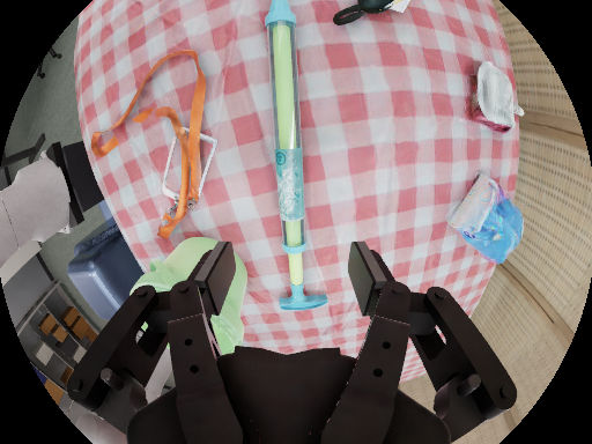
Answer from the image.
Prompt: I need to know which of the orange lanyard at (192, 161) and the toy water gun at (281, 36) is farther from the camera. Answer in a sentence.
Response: Between the orange lanyard at (192, 161) and the toy water gun at (281, 36), the greater distance from the camera belongs to the orange lanyard.

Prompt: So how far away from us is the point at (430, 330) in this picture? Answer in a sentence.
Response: The distance between the lens and the point at (430, 330) is 6.6 centimeters.

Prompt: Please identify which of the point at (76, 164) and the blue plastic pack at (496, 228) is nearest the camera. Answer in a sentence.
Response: Of the point at (76, 164) and the blue plastic pack at (496, 228), the camera is closer to the blue plastic pack at (496, 228).

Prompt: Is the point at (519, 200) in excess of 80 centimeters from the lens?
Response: no

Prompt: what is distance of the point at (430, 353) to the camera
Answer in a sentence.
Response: The depth of the point at (430, 353) is 5.9 centimeters.

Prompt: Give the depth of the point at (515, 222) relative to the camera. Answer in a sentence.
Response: Judging by eye, the point at (515, 222) is 18.4 centimeters from the camera.

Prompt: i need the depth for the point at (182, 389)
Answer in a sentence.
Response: The point at (182, 389) appears at a camera distance of 3.2 centimeters.

